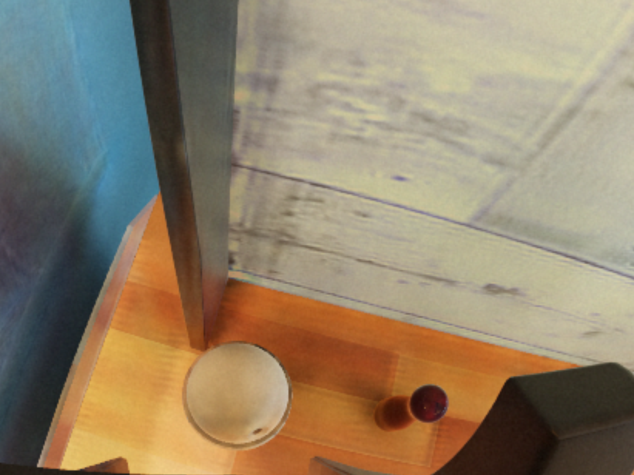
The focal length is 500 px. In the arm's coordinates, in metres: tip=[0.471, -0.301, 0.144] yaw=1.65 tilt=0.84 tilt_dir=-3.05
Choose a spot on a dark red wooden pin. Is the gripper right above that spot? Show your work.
Dark red wooden pin: at (426, 407)
Where the gripper would land: (222, 463)
Offset right in the image ~ 0.085 m
Offset up in the image ~ 0.019 m
Image right, in the arm's axes = (cos(yaw), sin(yaw)) = (cos(1.65), sin(1.65)) = (-0.079, 0.997)
Image up, in the arm's axes = (-sin(yaw), cos(yaw)) = (-0.997, -0.079)
Move = offset right * image right + offset up * image up = 0.085 * (-0.079, 0.997) + 0.019 * (-0.997, -0.079) = (-0.026, 0.083) m
New position = tip + move = (0.471, -0.301) + (-0.026, 0.083) = (0.445, -0.218) m
Distance to move = sqrt((-0.026)**2 + 0.083**2) = 0.087 m
Lined up (within 0.02 m)? 0.087 >= 0.02, so no
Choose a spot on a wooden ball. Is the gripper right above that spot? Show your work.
Wooden ball: at (252, 398)
Where the gripper would land: (222, 463)
Offset right in the image ~ 0.012 m
Offset up in the image ~ 0.026 m
Image right, in the arm's axes = (cos(yaw), sin(yaw)) = (cos(1.65), sin(1.65)) = (-0.079, 0.997)
Image up, in the arm's axes = (-sin(yaw), cos(yaw)) = (-0.997, -0.079)
Move = offset right * image right + offset up * image up = 0.012 * (-0.079, 0.997) + 0.026 * (-0.997, -0.079) = (-0.027, 0.010) m
New position = tip + move = (0.471, -0.301) + (-0.027, 0.010) = (0.444, -0.291) m
Distance to move = sqrt((-0.027)**2 + 0.010**2) = 0.029 m
Lined up (within 0.02 m)? 0.029 >= 0.02, so no
